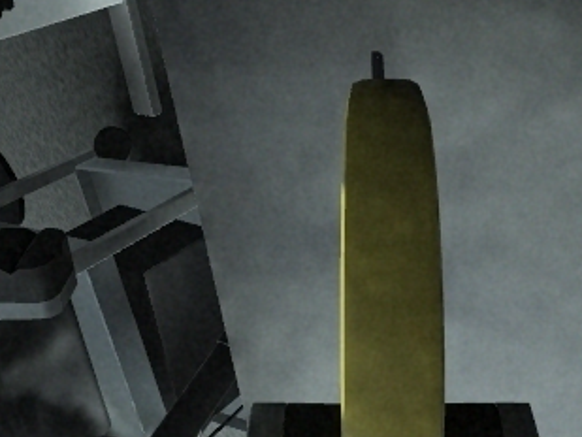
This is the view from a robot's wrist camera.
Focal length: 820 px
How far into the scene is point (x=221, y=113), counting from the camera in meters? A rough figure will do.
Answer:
It's 0.41 m away.
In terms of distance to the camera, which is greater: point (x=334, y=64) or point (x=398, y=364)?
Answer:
The farther one is point (x=334, y=64).
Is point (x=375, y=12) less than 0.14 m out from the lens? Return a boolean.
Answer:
false
